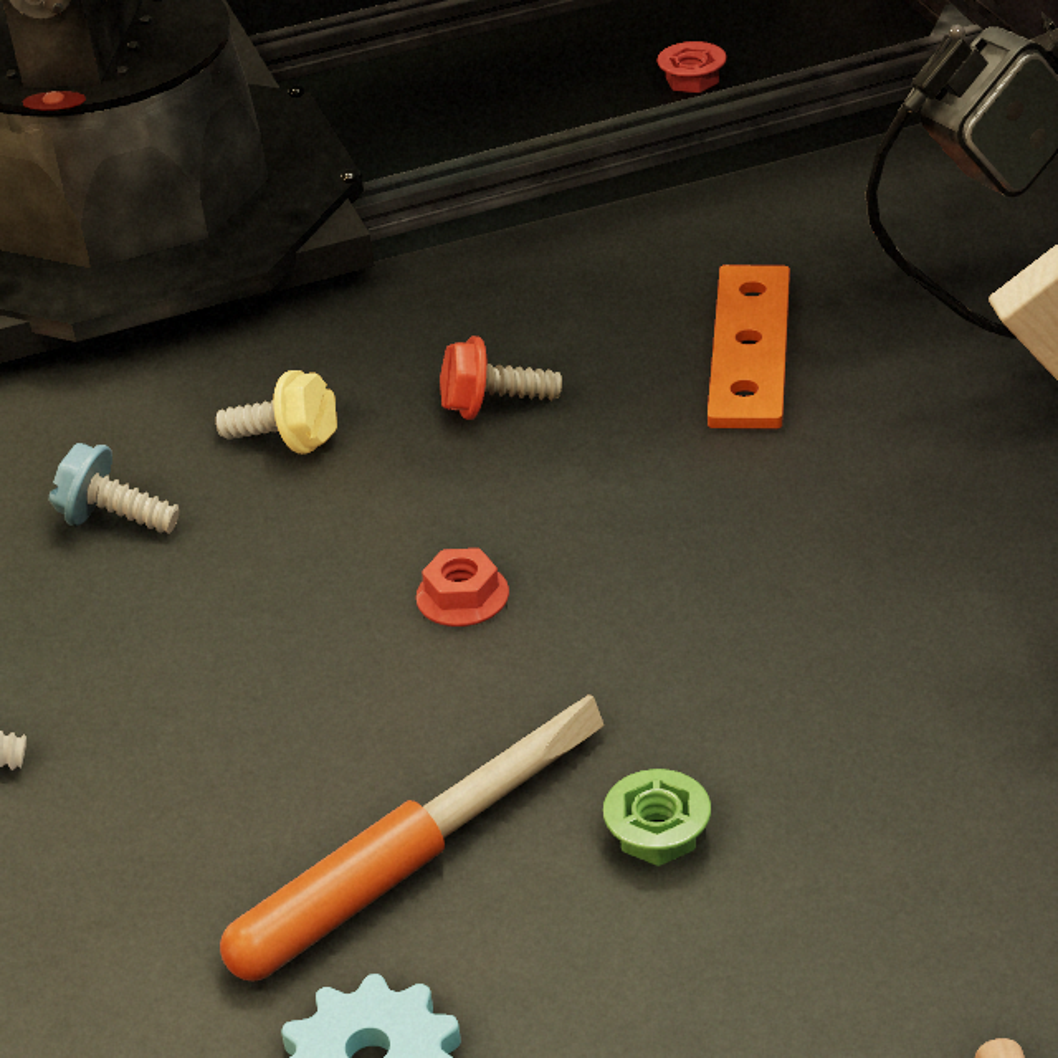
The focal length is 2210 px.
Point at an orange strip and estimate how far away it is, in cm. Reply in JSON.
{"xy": [744, 412], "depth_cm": 87.6}
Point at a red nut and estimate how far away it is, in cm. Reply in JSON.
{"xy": [450, 592], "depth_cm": 79.5}
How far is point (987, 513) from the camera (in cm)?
82.7
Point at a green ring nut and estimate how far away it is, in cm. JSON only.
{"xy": [647, 797], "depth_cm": 71.1}
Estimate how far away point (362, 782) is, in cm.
74.2
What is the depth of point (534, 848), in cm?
71.4
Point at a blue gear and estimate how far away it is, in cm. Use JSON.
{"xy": [404, 1010], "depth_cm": 65.5}
